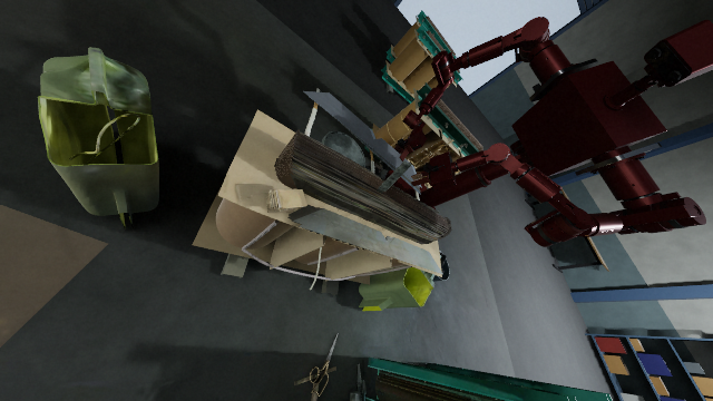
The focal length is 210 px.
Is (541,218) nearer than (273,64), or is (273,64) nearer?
(541,218)

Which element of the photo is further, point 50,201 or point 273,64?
point 273,64

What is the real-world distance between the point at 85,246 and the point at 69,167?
1.175 ft

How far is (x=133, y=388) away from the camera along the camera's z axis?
60.7cm

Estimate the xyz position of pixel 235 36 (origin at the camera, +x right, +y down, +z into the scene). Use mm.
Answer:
(-795, -1081, 1373)

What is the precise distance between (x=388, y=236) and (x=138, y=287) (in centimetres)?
84.0

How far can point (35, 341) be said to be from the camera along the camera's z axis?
1.771 ft

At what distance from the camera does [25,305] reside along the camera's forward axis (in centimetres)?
54.9

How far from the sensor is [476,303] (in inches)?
79.59

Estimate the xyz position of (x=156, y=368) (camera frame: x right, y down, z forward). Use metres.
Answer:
(-0.620, 0.520, 0.648)

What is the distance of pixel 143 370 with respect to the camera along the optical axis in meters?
0.630

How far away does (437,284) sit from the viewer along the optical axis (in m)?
1.738

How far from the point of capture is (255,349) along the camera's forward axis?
81.9 centimetres

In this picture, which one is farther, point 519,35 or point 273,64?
point 273,64

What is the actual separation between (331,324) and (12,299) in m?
0.988

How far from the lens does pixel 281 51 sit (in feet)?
5.274

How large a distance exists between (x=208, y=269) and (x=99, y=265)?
28.7cm
